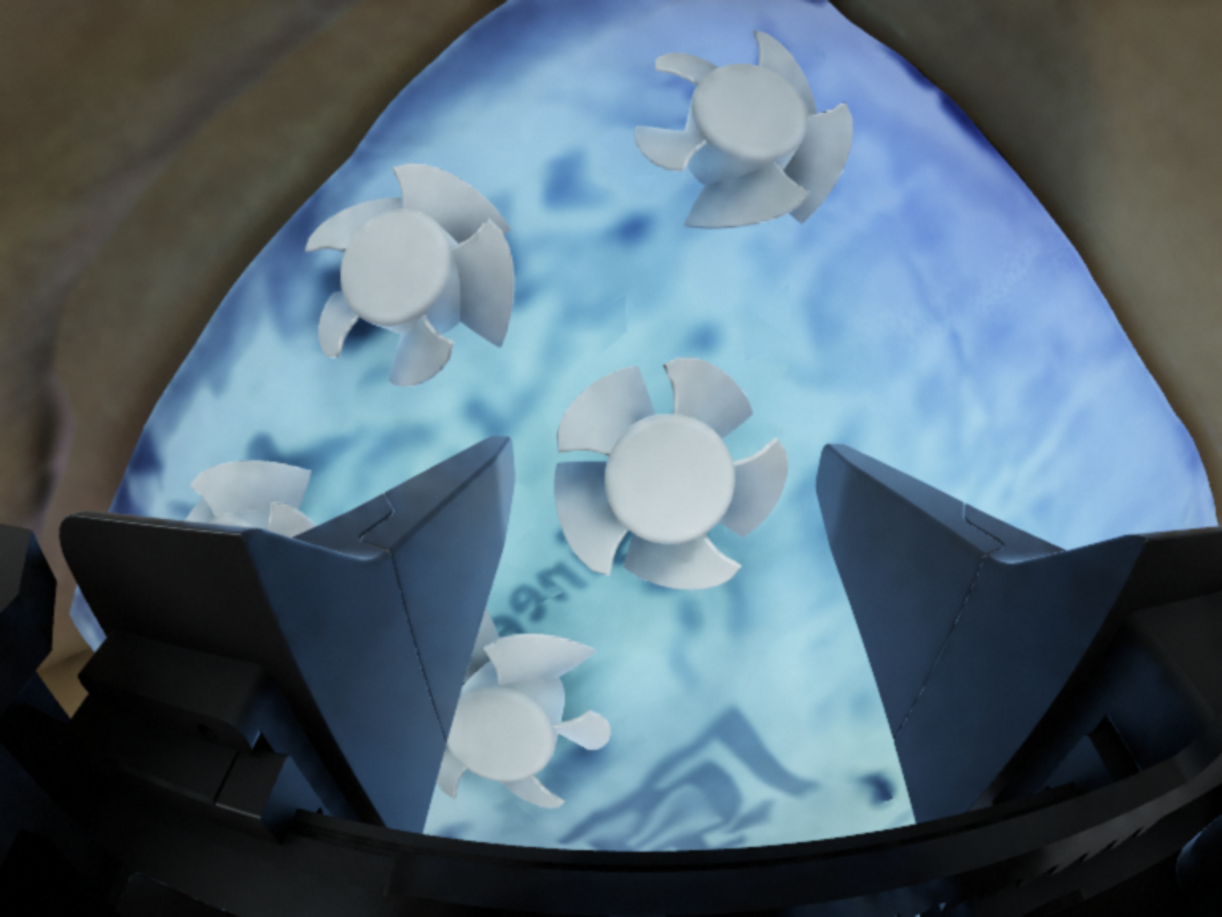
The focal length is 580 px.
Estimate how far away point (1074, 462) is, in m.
0.133
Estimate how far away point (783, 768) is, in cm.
13.2
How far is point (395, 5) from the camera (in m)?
0.093
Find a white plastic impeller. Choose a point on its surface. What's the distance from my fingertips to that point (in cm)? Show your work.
Where the fingertips would meet: pixel (669, 465), depth ≈ 11.2 cm
White plastic impeller: pixel (696, 473), depth ≈ 10.2 cm
Ahead = object depth − fingertip depth = 10.2 − 11.2 = -1.0 cm
Right of the fingertips ≈ 0.4 cm
Down from the fingertips ≈ 0.1 cm
Straight-line distance = √(ahead² + right² + down²) = √((-1.0)² + 0.4² + 0.1²) = 1.1 cm
